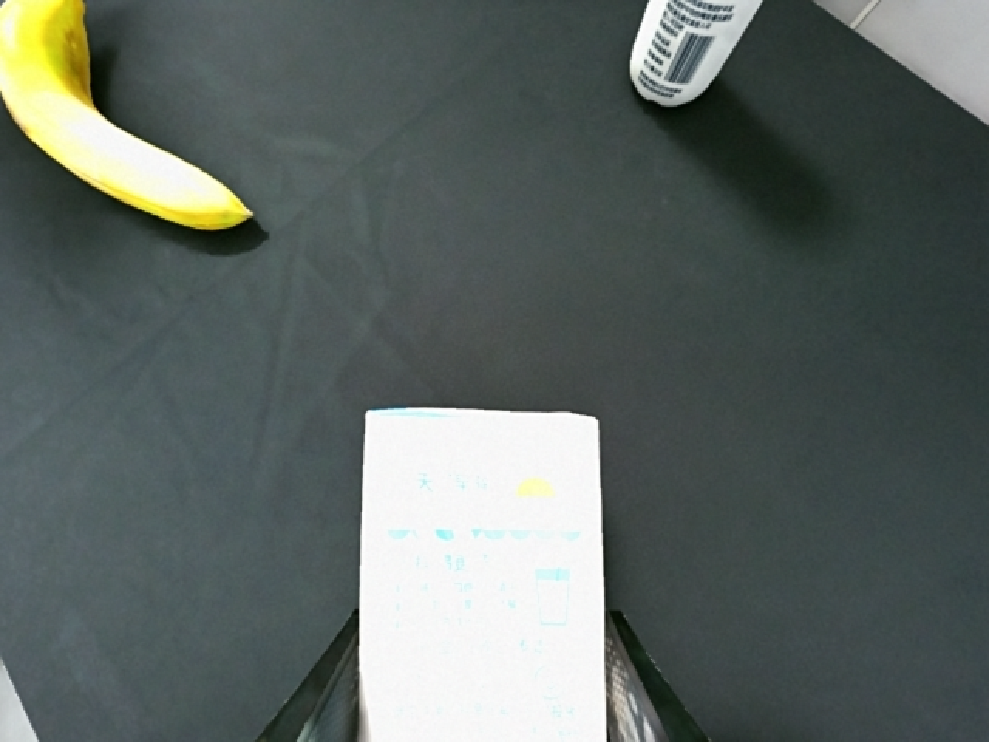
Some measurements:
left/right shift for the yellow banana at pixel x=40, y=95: 23.0 cm to the left
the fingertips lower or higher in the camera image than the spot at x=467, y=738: higher
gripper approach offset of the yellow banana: 12.6 cm
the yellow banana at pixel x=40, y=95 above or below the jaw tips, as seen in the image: above
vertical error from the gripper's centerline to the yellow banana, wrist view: 19.4 cm up
